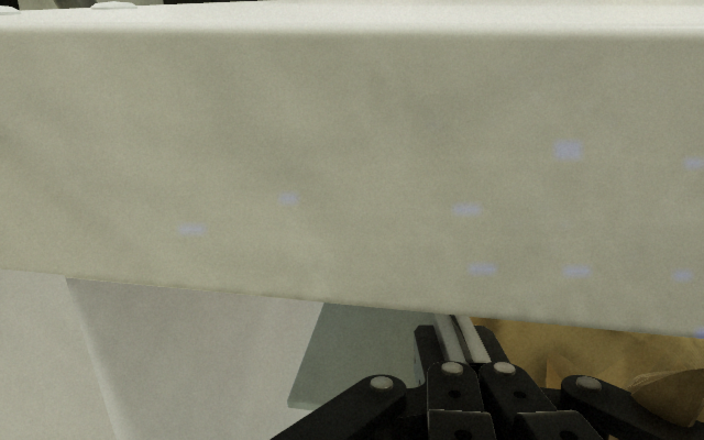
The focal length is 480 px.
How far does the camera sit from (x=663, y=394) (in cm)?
10.0

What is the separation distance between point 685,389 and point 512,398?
34 millimetres

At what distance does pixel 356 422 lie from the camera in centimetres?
10.1

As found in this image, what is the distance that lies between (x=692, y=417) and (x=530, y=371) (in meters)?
0.092

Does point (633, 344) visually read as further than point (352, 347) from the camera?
No

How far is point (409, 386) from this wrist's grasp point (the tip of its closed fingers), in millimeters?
70

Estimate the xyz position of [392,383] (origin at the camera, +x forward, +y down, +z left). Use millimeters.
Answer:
(114, 39, -10)

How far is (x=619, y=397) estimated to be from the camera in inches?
4.26

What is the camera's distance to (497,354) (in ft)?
0.451

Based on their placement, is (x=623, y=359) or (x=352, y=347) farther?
(x=352, y=347)

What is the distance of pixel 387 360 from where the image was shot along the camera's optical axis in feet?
0.784

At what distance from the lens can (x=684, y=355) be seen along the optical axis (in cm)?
20.3

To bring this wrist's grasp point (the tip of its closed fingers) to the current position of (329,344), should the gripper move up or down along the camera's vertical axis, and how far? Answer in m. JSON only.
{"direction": "down", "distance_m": 0.025}

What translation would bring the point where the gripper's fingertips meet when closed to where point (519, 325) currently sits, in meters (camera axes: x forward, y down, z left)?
(0.036, 0.004, -0.037)

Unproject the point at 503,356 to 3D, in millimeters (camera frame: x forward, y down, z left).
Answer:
(136, 39, -43)

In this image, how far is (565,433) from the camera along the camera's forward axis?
0.291 feet

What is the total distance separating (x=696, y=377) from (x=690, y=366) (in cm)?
13.4

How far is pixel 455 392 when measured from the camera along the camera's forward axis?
0.361ft

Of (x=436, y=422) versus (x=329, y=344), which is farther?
(x=329, y=344)

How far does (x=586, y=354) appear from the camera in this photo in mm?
192

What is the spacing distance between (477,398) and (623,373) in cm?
12.1

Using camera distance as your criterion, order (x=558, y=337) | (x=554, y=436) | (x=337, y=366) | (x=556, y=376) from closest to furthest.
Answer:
(x=554, y=436)
(x=556, y=376)
(x=558, y=337)
(x=337, y=366)

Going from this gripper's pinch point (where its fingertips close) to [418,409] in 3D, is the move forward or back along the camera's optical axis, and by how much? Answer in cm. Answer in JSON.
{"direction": "back", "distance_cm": 5.2}

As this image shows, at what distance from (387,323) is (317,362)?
0.048 meters

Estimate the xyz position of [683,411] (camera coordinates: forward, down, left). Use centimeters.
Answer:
(9.7, 3.9, -6.8)

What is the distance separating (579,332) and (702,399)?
10.6 centimetres

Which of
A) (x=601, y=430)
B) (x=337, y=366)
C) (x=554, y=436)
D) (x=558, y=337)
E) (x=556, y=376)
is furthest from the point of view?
(x=337, y=366)
